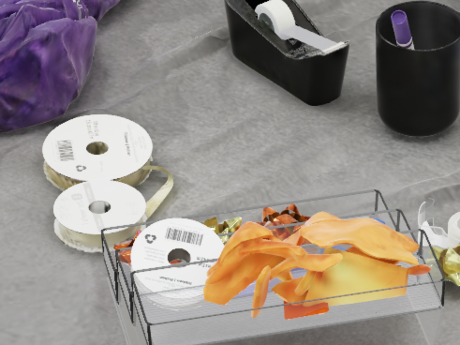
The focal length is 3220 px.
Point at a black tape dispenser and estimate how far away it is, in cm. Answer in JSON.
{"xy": [323, 75], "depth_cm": 301.7}
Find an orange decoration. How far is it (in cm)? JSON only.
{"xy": [327, 273], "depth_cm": 265.6}
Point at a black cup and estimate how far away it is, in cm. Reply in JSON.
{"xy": [435, 66], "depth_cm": 295.0}
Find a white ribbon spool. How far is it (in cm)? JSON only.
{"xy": [115, 206], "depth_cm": 288.0}
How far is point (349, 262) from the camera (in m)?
2.653
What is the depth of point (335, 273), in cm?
265.8
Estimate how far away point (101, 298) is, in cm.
280.9
